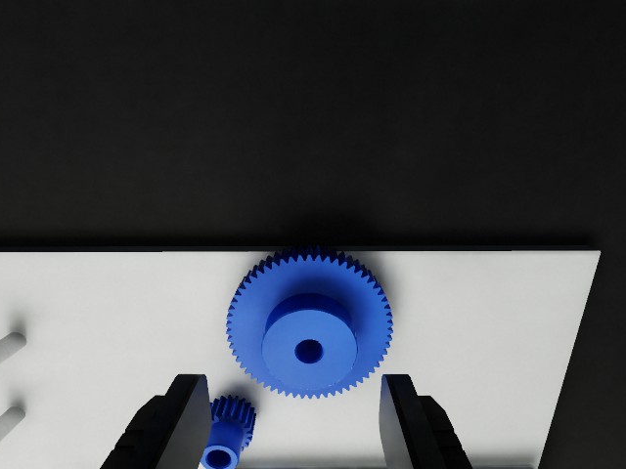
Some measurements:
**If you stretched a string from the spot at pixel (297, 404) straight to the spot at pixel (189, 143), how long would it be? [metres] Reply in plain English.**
From the spot at pixel (297, 404) to the spot at pixel (189, 143) it is 0.117 metres.

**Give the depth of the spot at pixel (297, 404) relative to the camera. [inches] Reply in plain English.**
The camera sees the spot at pixel (297, 404) at a depth of 5.6 inches.

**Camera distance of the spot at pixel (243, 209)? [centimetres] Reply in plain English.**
In this image, the depth of the spot at pixel (243, 209) is roughly 12.2 centimetres.

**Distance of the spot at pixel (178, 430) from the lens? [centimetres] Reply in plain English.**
Relative to the camera, the spot at pixel (178, 430) sits at a depth of 7.3 centimetres.

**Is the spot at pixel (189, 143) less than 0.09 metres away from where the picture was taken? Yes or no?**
no

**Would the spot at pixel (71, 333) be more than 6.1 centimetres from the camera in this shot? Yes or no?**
yes

